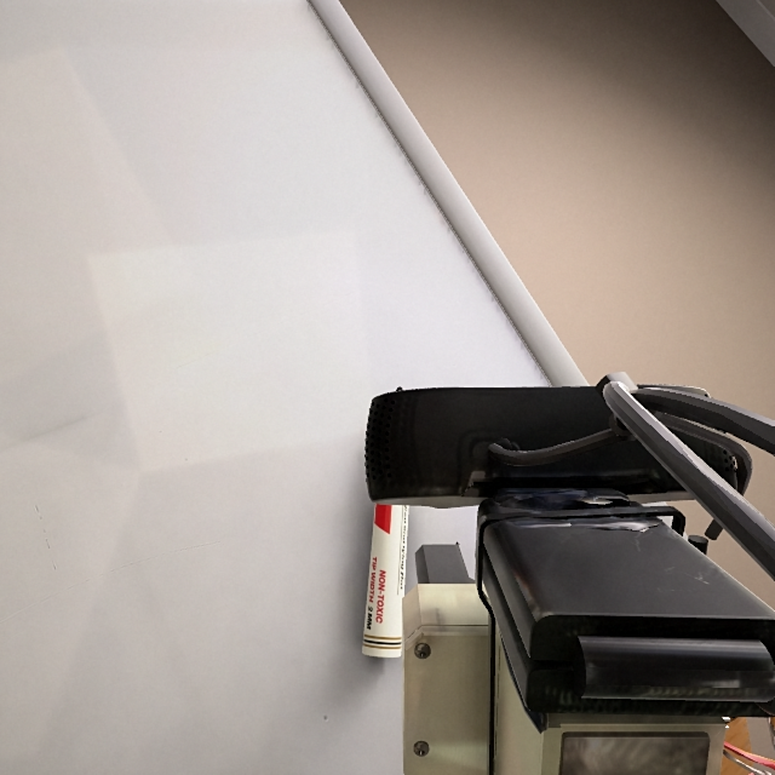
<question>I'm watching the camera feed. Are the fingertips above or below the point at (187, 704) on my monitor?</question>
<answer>The fingertips appear above the point at (187, 704) in the picture.</answer>
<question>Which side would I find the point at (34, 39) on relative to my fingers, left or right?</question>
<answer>My answer: left.</answer>
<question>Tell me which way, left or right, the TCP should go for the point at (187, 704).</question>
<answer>Easy: left.</answer>
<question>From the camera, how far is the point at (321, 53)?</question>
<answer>The point at (321, 53) sits about 35.0 cm away.</answer>
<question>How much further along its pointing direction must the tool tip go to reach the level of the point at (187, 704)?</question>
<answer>About 1.4 cm, forward only.</answer>
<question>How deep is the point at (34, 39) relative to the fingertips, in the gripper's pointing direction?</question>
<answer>17.2 cm in the pointing direction.</answer>
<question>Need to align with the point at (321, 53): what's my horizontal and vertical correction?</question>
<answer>4.2 cm to the left and 26.6 cm up should do it.</answer>
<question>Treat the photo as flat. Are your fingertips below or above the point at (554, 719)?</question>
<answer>In the photo, the fingertips are above the point at (554, 719).</answer>
